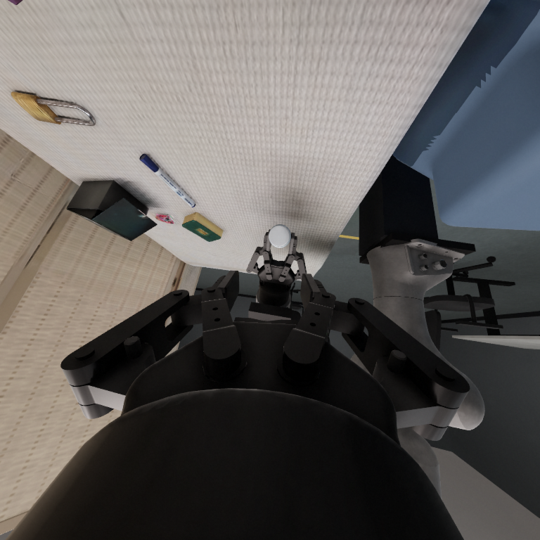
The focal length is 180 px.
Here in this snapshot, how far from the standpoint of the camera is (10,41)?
21.7cm

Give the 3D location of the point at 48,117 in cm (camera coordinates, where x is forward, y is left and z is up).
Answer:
(29.1, 36.0, 24.8)

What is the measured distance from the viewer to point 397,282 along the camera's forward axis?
0.453m

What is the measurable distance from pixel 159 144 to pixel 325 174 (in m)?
0.303

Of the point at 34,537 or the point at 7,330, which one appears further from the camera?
the point at 7,330

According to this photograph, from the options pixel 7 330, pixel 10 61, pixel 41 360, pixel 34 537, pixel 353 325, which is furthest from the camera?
pixel 41 360

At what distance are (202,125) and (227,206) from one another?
191mm

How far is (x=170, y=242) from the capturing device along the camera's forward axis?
761 mm

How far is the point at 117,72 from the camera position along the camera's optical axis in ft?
0.752

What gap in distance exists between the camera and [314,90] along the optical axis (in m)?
0.213

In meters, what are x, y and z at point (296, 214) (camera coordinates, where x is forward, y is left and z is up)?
(0.440, -0.065, 0.136)

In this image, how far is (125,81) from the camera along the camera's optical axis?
0.778 ft

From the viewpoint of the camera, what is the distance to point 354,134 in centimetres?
24.9

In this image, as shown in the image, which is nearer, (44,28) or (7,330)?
(44,28)

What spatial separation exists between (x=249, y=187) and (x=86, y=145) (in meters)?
0.322

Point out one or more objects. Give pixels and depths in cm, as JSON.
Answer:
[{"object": "black box", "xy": [91, 200], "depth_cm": 42.1}, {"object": "brass padlock", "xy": [41, 107], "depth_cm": 27.9}]

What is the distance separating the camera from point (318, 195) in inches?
14.45

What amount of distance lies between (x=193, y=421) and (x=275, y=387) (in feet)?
0.123
